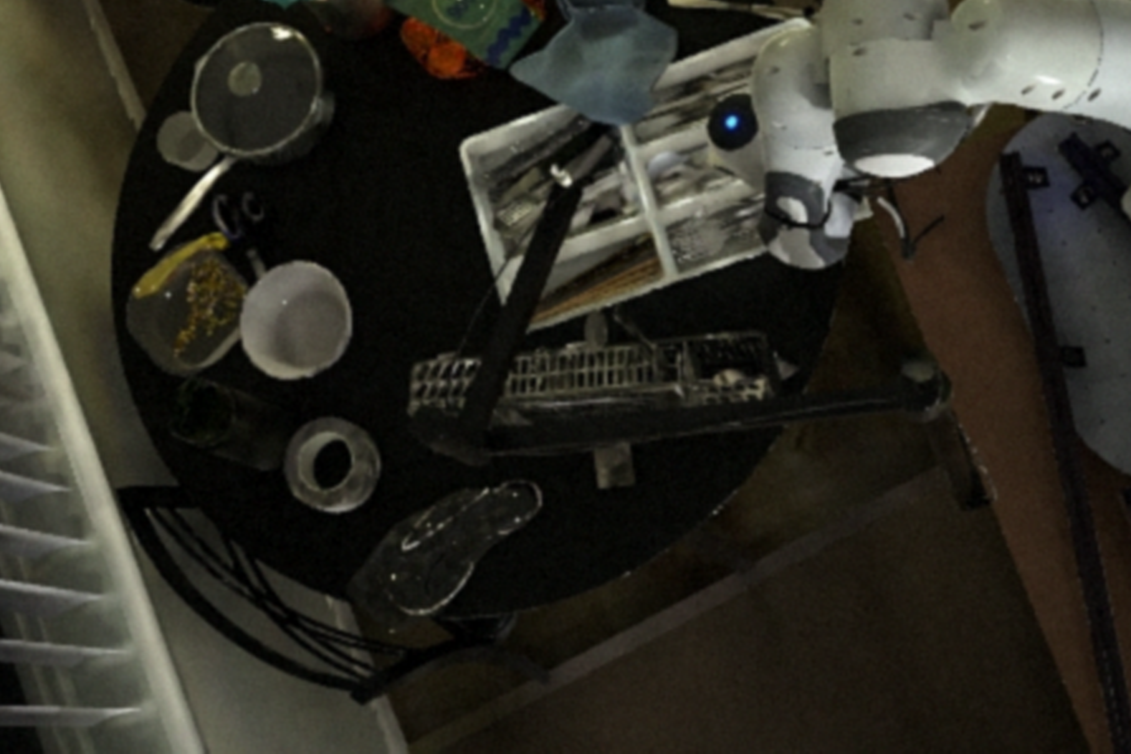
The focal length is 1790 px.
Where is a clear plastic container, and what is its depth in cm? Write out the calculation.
Pixel: (170, 325)
Endpoints: (146, 352), (232, 267)
Span in pixels = √((232 - 146)² + (352 - 267)²) = 121 px
Real span ≈ 16.9 cm
Depth = focal length × real span / span in pixels = 1790 × 16.9 / 121 = 250.0 cm
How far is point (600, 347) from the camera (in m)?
2.21
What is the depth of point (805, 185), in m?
1.82
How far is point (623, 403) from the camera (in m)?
2.22
